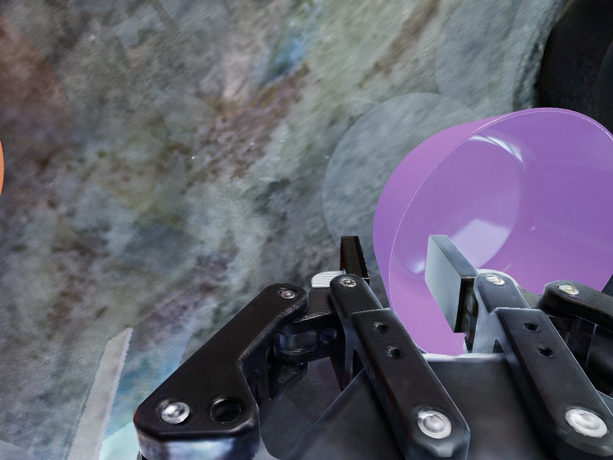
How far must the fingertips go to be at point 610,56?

I estimate 13.0 cm.

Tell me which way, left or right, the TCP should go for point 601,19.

Confirmed: right.

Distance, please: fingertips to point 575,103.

11.6 cm from the fingertips.

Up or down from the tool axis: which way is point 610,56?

Shift up.

